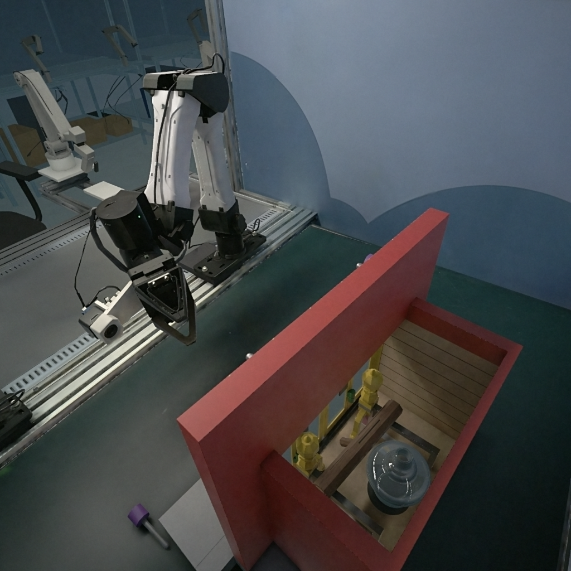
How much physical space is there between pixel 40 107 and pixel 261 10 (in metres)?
0.758

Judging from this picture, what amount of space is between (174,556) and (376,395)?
32.4 centimetres

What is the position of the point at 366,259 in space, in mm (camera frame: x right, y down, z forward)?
(109, -35, 505)

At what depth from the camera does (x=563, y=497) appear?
0.501m

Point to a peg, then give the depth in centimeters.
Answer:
[135, 514], 48.5 centimeters

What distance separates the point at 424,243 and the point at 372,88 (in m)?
0.570

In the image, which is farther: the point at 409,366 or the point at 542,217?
the point at 542,217

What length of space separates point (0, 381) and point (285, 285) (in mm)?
573

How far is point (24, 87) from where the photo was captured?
1.110 metres

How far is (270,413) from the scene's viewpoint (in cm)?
29.4

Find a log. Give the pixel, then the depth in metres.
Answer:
(366, 443), 0.467 metres

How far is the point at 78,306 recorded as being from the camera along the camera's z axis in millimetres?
827

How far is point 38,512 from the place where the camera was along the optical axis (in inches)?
20.11

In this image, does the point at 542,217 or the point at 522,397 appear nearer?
the point at 522,397

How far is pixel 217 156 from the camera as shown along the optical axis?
72.9 centimetres

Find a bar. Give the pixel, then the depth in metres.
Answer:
[407, 432], 0.498 metres

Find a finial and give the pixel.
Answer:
(372, 381)

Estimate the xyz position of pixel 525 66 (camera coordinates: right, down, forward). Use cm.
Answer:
(41.7, -38.0, 65.0)

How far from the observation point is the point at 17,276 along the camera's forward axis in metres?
0.920

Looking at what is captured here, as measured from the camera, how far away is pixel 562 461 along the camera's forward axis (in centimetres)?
53.7

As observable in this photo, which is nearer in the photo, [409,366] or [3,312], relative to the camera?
[409,366]
